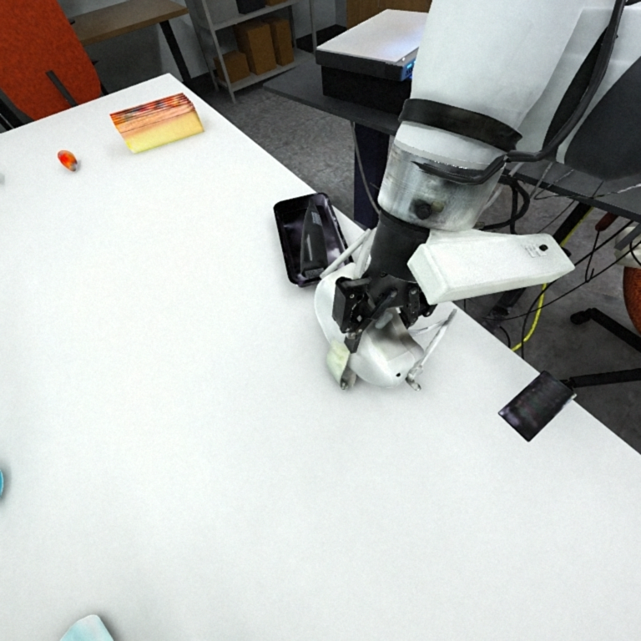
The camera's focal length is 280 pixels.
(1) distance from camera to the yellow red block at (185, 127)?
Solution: 32.5 inches
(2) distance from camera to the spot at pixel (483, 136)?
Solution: 7.0 inches
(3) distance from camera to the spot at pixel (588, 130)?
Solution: 7.6 inches
